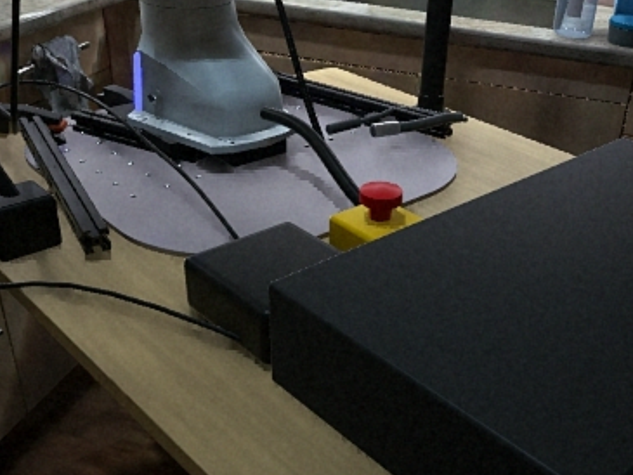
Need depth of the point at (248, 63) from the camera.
~957 millimetres

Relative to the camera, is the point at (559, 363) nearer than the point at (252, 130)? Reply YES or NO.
YES

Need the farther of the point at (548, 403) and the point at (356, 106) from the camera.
the point at (356, 106)

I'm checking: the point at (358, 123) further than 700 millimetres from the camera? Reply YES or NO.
YES

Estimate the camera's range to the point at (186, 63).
~939 millimetres

